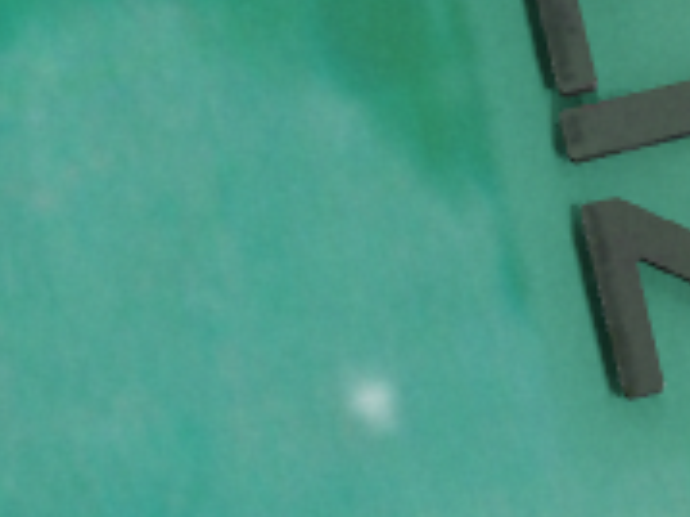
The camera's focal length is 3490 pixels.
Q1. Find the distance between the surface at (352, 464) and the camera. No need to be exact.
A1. About 32 cm.

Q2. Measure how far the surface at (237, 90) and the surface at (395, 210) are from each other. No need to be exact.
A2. About 2 cm.

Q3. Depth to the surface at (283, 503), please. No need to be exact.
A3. About 32 cm.

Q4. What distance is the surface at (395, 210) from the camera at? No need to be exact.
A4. About 32 cm.

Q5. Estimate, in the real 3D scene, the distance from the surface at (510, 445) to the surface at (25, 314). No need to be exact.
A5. About 5 cm.

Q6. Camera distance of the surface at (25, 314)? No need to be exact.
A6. About 32 cm.

